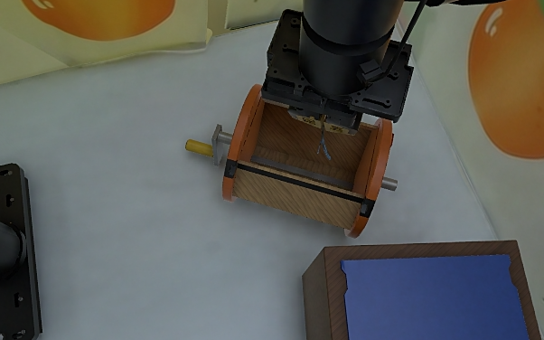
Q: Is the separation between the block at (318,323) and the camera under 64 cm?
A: yes
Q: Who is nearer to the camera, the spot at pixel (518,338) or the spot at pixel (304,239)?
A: spot at pixel (518,338)
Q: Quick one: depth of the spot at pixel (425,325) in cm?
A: 32.8
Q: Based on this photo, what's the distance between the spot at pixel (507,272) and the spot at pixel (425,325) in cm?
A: 7.8
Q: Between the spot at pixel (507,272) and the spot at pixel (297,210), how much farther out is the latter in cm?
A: 10.2
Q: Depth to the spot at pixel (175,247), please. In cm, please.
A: 50.3
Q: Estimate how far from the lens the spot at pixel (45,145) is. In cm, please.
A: 54.1
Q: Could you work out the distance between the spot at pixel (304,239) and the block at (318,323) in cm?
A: 13.9
